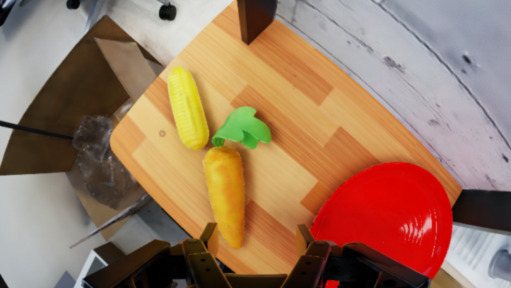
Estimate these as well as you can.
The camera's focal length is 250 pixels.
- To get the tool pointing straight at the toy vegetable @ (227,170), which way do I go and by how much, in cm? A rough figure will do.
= 3 left, 4 up
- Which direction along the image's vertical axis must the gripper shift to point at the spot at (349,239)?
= down
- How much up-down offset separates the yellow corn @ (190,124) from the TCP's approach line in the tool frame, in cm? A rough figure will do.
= 8 up
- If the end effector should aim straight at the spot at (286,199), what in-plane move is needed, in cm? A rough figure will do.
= 3 right, 1 up
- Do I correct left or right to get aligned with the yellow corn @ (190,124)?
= left
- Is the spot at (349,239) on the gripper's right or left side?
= right
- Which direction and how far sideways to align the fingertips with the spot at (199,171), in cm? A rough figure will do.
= 6 left
